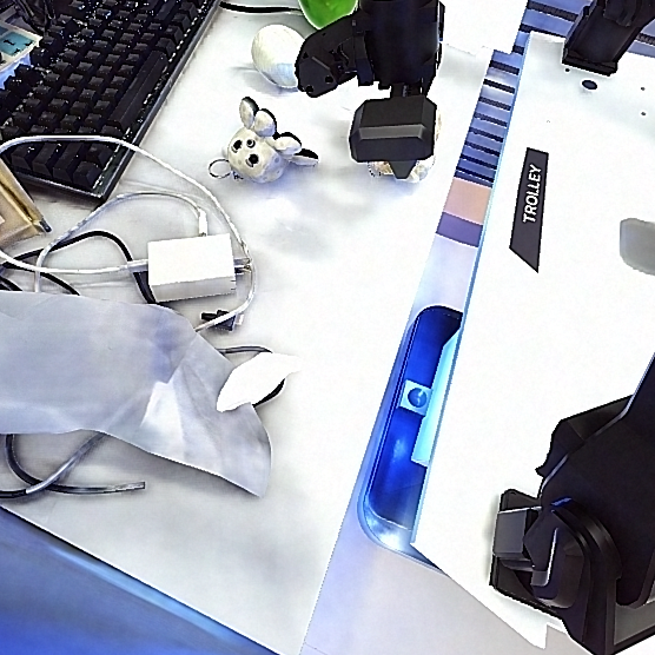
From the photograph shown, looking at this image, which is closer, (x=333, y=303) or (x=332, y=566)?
(x=333, y=303)

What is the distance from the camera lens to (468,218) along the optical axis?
129.6cm

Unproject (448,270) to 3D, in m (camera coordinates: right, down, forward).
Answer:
(0.351, -0.177, 1.329)

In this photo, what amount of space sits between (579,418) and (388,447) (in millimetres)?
757

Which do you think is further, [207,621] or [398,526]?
[398,526]

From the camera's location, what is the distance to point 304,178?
44.1cm

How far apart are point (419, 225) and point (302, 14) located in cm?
36.1

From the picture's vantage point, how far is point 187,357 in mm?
318

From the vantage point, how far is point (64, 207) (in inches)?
15.26

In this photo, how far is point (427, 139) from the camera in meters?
0.308

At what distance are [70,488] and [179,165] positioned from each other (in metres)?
0.304

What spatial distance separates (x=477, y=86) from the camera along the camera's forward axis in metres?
0.540

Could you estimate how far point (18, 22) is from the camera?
0.489 m

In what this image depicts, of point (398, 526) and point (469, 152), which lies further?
point (469, 152)

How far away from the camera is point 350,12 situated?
532mm

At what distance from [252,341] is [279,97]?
307 millimetres

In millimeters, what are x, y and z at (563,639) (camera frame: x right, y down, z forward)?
(464, 612, 982)
